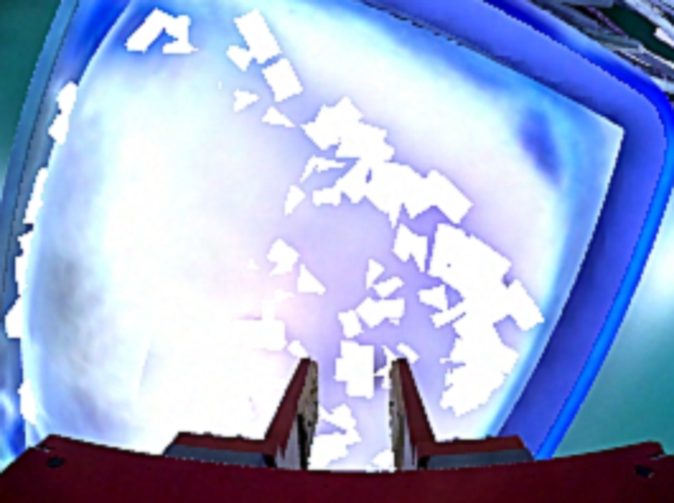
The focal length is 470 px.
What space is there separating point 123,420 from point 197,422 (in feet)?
0.10

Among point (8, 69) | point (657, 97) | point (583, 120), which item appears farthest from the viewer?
point (8, 69)

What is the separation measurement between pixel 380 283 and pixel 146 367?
0.10 metres

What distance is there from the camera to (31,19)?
203 mm

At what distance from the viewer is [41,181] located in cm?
17.9

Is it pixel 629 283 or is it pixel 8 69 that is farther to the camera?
pixel 8 69

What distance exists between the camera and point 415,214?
0.570 ft

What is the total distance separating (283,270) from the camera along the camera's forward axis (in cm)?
17.7

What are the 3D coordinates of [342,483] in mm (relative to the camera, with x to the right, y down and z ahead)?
(0, 45, 85)

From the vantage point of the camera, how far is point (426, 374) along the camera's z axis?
183 millimetres

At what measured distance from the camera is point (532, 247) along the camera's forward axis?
0.591ft

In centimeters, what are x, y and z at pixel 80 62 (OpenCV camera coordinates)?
(-11.4, -8.0, 17.6)

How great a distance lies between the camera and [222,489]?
82mm

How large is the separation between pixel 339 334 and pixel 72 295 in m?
0.11

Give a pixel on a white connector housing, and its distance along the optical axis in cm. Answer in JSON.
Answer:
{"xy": [245, 328], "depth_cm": 17.9}

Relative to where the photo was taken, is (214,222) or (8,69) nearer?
(214,222)

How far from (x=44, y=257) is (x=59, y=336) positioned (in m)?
0.03

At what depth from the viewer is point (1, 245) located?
17.9 cm
